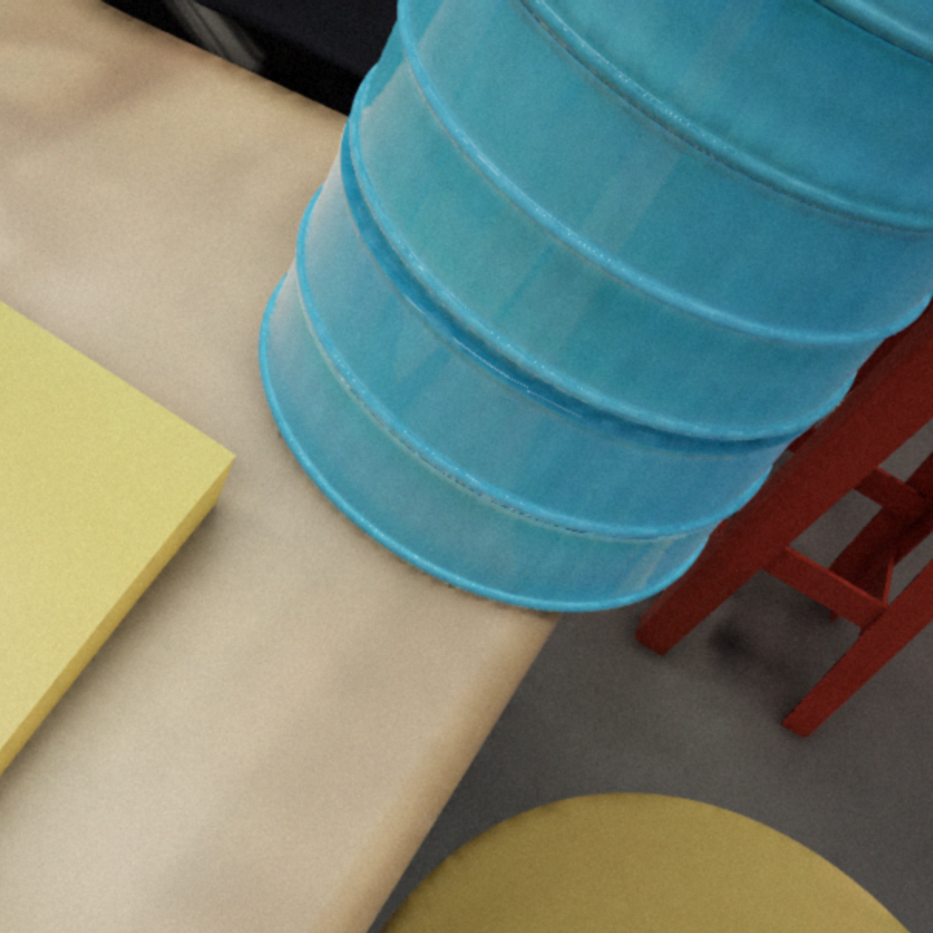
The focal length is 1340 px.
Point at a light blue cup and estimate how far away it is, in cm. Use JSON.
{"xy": [600, 207], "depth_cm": 13.3}
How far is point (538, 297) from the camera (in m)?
0.142
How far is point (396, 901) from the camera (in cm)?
129.3
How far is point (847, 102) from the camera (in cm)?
12.0
